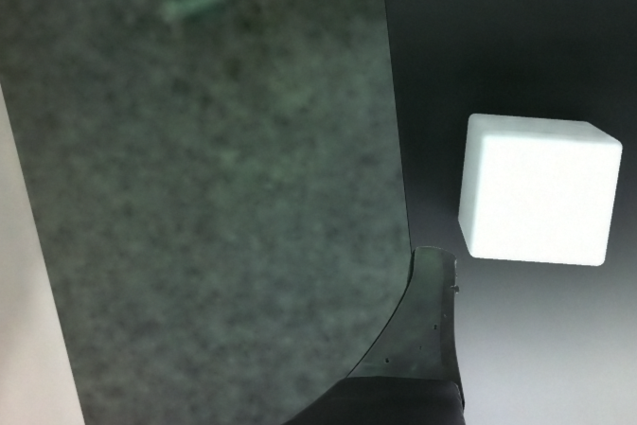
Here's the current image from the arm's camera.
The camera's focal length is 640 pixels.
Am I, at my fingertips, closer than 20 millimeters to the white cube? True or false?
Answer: False.
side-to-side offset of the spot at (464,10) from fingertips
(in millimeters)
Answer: Left 23 millimeters.
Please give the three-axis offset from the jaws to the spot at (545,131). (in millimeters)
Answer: Left 4 millimeters, up 19 millimeters, forward 46 millimeters.
